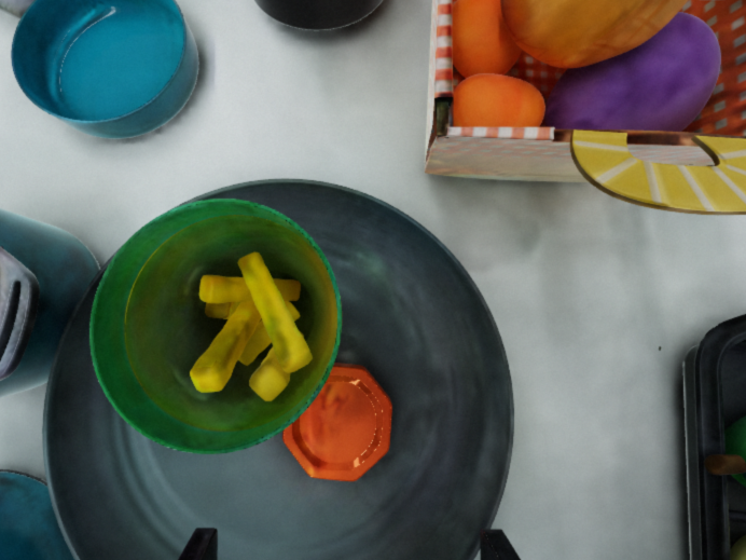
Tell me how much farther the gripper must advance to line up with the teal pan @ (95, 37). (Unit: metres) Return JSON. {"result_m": 0.123}
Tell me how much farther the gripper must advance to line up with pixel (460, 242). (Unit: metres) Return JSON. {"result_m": 0.108}
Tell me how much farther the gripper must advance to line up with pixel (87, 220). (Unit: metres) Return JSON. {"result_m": 0.108}
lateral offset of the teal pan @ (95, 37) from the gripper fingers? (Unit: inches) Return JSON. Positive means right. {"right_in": -7.3}
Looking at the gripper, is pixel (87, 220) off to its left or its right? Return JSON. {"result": "left"}
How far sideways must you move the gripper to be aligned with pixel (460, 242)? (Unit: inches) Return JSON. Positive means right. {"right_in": 3.1}
